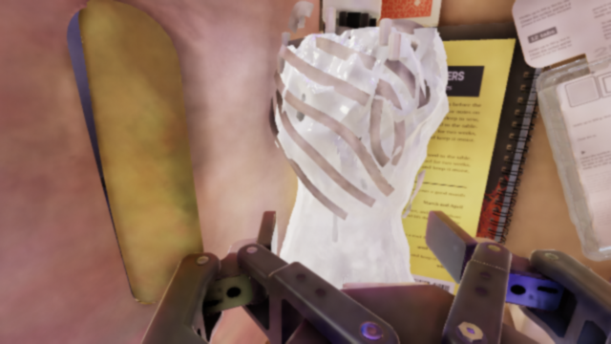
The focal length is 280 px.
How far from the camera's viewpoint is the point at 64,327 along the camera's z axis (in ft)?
0.258

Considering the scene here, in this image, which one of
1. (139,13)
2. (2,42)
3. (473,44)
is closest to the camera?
(2,42)

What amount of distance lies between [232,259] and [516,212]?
23.2cm

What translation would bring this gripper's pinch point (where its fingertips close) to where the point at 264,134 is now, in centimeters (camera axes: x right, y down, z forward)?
(-5.2, -5.1, 0.4)

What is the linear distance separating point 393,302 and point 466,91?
15.7cm

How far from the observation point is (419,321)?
81 mm

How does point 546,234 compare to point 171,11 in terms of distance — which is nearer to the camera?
point 171,11

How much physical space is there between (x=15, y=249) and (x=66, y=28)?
5.7 cm

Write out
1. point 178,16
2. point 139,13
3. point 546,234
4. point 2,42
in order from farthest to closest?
point 546,234, point 178,16, point 139,13, point 2,42

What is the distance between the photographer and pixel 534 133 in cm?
20.8

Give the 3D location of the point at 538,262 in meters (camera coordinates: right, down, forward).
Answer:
(0.090, 0.035, 0.106)

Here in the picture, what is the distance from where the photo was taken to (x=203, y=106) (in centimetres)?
12.4

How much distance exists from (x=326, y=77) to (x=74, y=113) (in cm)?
10.1

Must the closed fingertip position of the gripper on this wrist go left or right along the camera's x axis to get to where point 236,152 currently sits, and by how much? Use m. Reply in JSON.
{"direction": "left", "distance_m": 0.064}

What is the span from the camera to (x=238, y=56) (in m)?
0.143

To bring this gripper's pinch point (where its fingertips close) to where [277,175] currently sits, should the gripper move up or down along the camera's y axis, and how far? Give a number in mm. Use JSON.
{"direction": "up", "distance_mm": 24}

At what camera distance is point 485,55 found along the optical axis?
0.576 ft

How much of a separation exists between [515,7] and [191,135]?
0.639 feet

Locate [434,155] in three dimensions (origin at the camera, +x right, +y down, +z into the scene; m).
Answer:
(0.095, -0.012, 0.203)

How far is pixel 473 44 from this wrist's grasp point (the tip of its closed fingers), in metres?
0.134

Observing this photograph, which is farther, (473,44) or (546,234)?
(546,234)

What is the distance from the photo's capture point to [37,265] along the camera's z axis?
7.1 cm

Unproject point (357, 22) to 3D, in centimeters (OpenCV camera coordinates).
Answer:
(3.0, -8.7, 16.1)

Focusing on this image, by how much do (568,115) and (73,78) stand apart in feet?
0.774

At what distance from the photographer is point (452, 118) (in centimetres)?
19.2

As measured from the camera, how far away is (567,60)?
0.190 meters

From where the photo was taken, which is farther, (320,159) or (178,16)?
(320,159)
